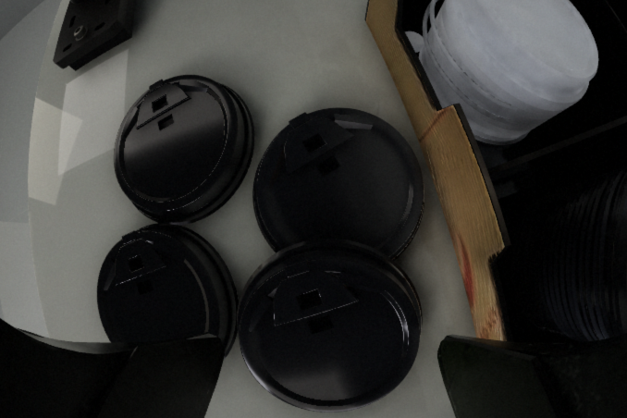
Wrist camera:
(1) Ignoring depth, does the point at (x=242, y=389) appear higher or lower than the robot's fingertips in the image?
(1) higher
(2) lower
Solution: (2) lower
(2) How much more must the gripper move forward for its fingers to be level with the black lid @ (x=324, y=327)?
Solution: 18mm
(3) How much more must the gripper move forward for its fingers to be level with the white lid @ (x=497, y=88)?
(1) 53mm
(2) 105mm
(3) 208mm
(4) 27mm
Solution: (1) 53mm
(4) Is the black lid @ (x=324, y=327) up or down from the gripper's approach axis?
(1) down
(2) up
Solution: (1) down
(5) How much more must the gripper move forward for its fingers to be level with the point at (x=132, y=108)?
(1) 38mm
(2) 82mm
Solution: (2) 82mm
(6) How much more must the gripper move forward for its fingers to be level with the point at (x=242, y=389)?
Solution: 13mm
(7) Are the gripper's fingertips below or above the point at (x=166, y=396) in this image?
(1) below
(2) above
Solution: (2) above
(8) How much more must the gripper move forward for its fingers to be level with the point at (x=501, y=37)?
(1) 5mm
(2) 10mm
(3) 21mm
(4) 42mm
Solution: (4) 42mm
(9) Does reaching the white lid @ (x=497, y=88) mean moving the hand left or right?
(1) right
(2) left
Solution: (1) right
